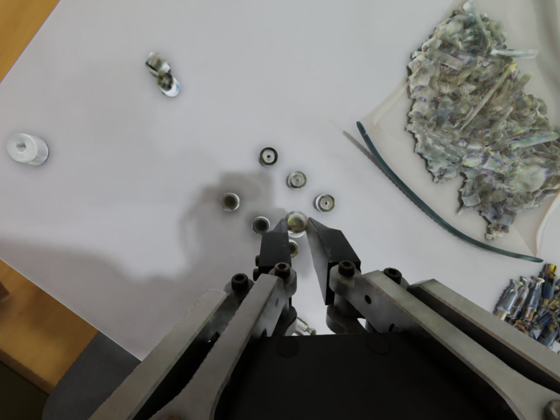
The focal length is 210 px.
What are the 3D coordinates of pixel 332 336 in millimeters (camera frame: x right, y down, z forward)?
(11, 28, 45)

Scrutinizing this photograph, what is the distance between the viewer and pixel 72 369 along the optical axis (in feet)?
1.38

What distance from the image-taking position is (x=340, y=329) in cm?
7.0

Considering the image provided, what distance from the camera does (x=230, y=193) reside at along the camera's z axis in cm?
17.1

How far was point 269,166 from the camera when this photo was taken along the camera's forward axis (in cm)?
18.0

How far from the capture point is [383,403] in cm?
3.4

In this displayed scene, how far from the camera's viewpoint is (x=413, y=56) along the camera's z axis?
176 millimetres

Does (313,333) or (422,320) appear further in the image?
(313,333)

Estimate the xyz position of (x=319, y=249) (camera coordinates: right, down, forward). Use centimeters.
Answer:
(1.7, 1.8, 9.1)

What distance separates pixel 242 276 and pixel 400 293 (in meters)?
0.04

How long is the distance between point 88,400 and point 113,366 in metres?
0.09

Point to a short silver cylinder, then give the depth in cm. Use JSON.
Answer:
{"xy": [294, 219], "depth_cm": 13.5}

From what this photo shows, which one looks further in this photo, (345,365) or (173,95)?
(173,95)

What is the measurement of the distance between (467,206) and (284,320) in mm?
202

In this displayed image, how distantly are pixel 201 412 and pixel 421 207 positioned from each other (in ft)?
0.68

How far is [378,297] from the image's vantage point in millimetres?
52

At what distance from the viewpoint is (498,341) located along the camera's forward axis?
1.50 inches
